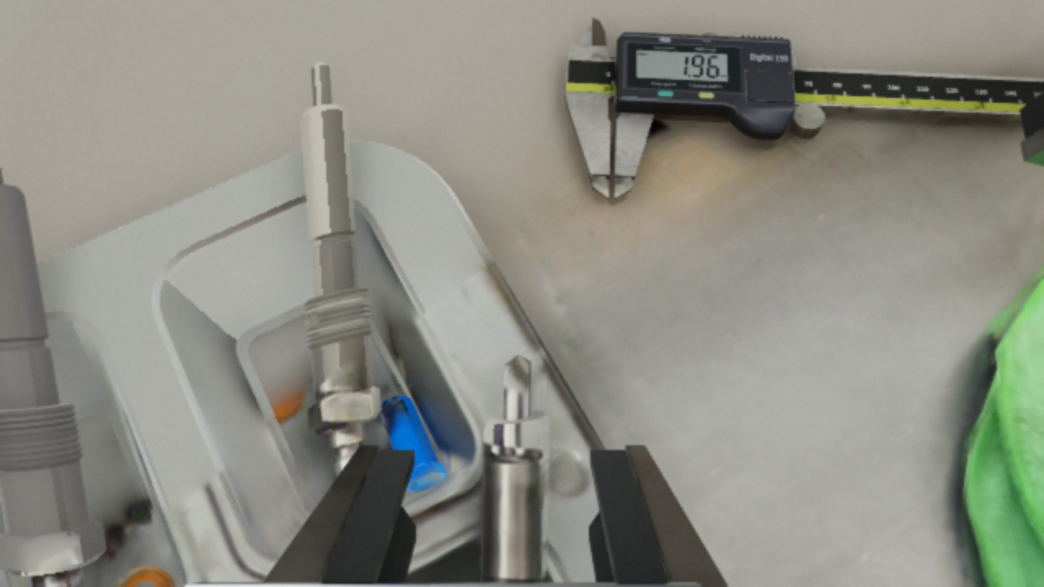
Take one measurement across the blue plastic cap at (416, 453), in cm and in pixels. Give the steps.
Actual size ≈ 2.8 cm
Opposite edges: (396, 396), (429, 488)
Apparent size = √((429 − 396)² + (488 − 396)²) = 98 px
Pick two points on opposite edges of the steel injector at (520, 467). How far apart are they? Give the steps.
Actual size ≈ 1.6 cm
Opposite edges: (483, 467), (549, 468)
Apparent size = √((549 − 483)² + (468 − 467)²) = 66 px
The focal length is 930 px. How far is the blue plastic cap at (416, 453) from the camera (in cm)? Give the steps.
Depth = focal length × actual size / apparent size = 930 × 2.8 / 98 = 26.6 cm
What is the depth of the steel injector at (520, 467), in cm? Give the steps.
Depth = focal length × actual size / apparent size = 930 × 1.6 / 66 = 22.5 cm
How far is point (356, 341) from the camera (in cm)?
25.3
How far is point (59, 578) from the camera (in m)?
0.24
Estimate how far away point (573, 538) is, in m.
0.23
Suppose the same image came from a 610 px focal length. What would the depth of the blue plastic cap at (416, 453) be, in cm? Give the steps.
Depth = focal length × actual size / apparent size = 610 × 2.8 / 98 = 17.4 cm
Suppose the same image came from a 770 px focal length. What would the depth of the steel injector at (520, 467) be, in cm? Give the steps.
Depth = focal length × actual size / apparent size = 770 × 1.6 / 66 = 18.7 cm
